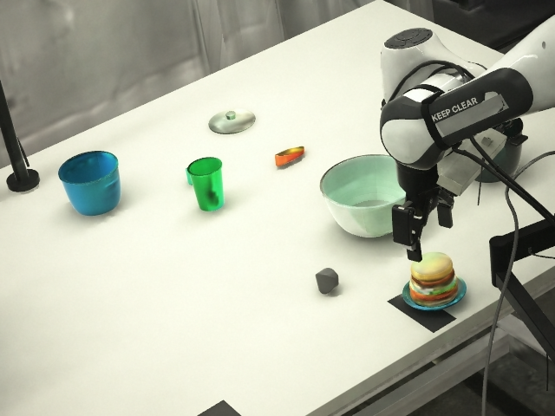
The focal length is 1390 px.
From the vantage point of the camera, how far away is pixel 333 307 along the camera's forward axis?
7.058 ft

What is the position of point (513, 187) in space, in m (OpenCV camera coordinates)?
(0.296, -0.026, 1.743)

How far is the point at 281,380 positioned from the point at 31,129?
100.8 cm

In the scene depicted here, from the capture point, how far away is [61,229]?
2.443m

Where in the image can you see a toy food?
(442, 282)

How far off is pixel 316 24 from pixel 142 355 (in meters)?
1.323

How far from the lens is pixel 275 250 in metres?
2.298

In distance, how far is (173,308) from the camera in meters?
2.206

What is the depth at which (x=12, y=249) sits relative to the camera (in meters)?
2.412

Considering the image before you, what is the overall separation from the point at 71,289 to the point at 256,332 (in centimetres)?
35.0

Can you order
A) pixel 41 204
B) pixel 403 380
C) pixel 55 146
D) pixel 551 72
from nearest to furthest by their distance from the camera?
1. pixel 551 72
2. pixel 41 204
3. pixel 55 146
4. pixel 403 380

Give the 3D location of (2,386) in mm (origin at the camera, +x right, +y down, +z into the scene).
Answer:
(-416, 271, 2102)

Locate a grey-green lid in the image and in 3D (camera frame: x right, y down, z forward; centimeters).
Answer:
[227, 126], at (-9.5, -15.6, 264.6)

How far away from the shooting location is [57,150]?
2.676m

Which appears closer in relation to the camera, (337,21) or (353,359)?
(353,359)

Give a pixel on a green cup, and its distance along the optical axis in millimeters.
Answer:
(210, 195), 2402 millimeters

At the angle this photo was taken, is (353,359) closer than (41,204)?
Yes

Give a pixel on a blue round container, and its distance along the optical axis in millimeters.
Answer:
(88, 176), 2517 millimeters

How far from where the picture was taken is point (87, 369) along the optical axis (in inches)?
83.01

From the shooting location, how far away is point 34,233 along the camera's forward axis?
8.017 feet

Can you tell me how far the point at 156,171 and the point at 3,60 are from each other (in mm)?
408
